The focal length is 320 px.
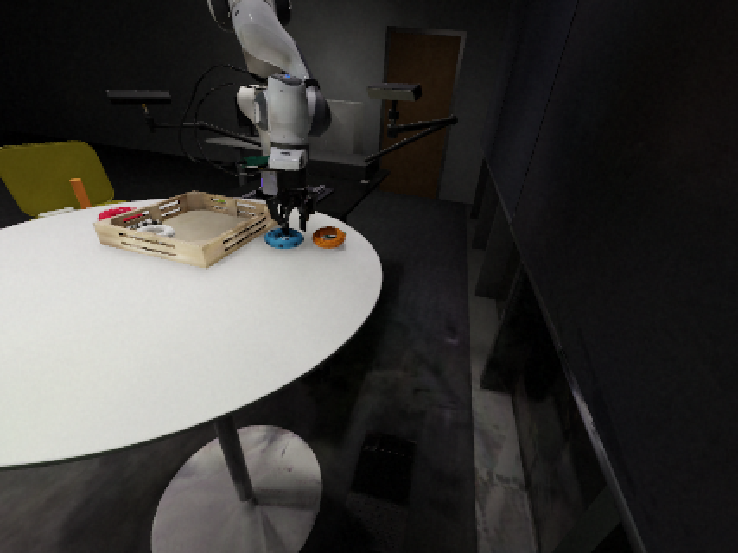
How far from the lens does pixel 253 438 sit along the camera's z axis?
58.04 inches

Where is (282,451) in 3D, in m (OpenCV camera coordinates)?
(-0.389, 0.778, 1.427)

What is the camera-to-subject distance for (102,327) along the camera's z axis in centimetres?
53.4

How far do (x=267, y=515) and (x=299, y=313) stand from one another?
1.067 metres

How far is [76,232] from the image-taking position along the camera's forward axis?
0.813 metres

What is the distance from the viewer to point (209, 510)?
1222 mm

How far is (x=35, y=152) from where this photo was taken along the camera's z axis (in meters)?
1.606

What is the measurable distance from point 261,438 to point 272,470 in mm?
167

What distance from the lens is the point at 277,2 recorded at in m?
0.886

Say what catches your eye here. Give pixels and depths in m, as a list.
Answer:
- blue ring (272,237): 0.812 m
- wooden tray (199,246): 0.686 m
- orange ring (334,241): 0.831 m

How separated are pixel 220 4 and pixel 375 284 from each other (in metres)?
0.844

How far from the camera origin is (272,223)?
92.4 centimetres

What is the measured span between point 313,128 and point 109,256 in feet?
1.793

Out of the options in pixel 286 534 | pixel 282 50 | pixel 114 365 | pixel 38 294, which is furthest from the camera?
pixel 286 534

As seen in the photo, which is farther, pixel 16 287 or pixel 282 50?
pixel 282 50

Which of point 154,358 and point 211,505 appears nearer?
point 154,358

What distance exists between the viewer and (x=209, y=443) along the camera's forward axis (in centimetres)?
144.3

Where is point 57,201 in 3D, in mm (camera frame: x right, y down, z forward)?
(-1586, -381, 1691)
